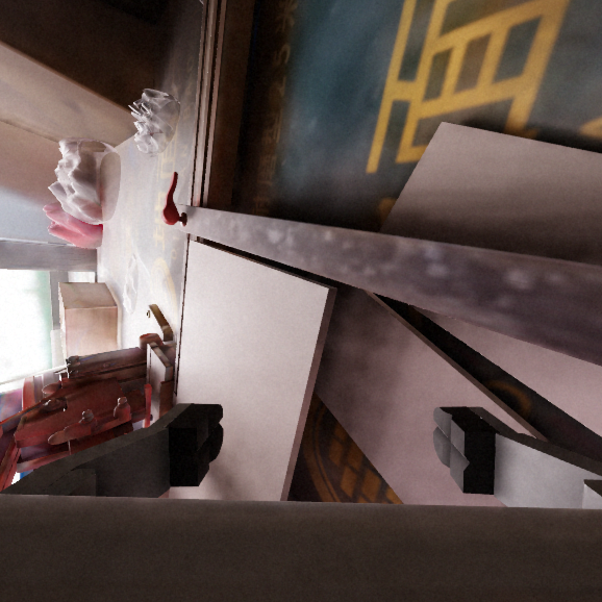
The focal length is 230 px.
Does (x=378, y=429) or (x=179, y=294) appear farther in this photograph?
(x=179, y=294)

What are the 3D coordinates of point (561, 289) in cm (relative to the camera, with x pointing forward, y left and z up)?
(7.1, -8.8, 0.4)

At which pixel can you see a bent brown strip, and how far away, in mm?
(152, 316), 505 mm

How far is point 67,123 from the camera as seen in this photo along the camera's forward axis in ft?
2.102

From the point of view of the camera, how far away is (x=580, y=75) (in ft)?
0.328

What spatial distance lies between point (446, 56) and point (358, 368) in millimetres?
213

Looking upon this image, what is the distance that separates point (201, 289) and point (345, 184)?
192mm

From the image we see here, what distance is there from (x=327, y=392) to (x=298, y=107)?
0.887ft

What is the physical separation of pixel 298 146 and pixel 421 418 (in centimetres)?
25.7

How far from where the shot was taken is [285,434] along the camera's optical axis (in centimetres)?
17.8

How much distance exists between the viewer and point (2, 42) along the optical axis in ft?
1.207

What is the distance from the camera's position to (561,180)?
10.1cm

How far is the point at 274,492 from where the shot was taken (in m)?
0.192

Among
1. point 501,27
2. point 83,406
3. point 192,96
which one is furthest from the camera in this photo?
point 192,96

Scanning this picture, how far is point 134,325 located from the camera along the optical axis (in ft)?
2.235

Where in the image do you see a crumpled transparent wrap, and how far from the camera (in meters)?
[156,130], 0.427 meters

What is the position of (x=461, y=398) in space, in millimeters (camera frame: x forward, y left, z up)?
(128, -94, -56)

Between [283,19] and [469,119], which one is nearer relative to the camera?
[469,119]

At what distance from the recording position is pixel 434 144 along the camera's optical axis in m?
0.136
